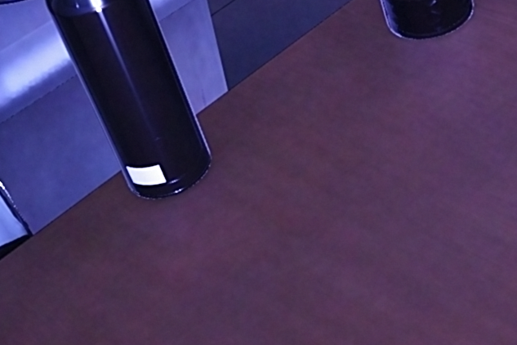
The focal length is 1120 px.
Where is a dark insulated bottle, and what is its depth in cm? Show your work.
Position in the image: (136, 109)
Endpoints: (90, 103), (174, 64)
Span in pixels = √((174 − 90)² + (103 − 64)²) = 93 px
Actual span ≈ 6.4 cm
Distance = focal length × actual span / span in pixels = 1120 × 6.4 / 93 = 77.1 cm
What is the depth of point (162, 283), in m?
0.756
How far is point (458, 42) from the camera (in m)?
0.899
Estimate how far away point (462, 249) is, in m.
0.717
